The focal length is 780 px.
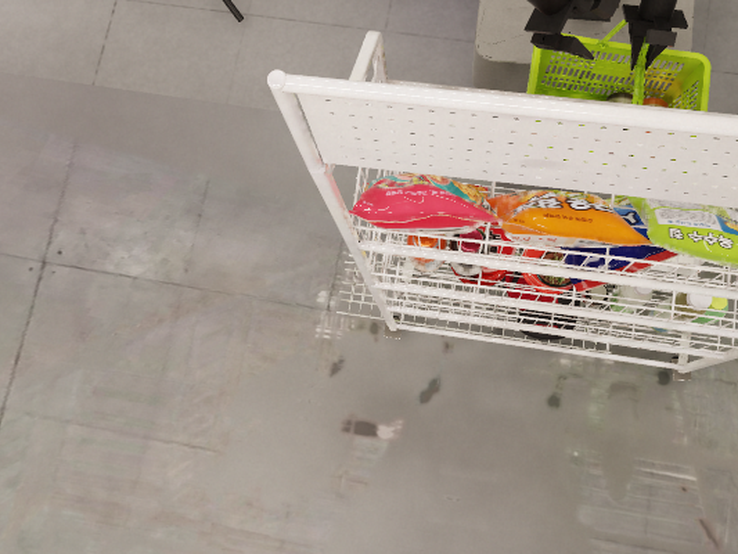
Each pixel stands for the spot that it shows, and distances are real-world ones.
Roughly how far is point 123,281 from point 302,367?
0.540 meters

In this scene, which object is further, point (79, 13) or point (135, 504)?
point (79, 13)

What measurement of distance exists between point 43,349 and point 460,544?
118.5 cm

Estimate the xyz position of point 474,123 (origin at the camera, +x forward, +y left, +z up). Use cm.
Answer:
(61.4, -8.2, 12.0)

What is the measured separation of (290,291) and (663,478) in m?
1.021

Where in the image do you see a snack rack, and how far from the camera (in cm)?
[398, 118], 62.6 cm

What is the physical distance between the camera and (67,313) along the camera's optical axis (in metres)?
2.087

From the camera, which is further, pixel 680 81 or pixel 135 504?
pixel 135 504

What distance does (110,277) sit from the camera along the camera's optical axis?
2097mm

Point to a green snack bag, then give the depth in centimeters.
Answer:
[712, 234], 89.1 centimeters

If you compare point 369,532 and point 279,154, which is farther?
point 279,154

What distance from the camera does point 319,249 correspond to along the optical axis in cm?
205.9

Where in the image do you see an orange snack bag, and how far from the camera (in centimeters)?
[551,213], 91.8 centimeters

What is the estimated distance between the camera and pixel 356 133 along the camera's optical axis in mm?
672

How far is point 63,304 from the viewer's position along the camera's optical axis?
2094 mm

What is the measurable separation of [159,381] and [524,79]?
3.925 feet

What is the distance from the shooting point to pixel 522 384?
1938mm

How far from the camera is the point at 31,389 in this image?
2052mm

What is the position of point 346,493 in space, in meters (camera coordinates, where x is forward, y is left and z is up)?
(1.922, 0.054, -0.531)

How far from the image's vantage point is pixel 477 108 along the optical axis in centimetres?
57.0
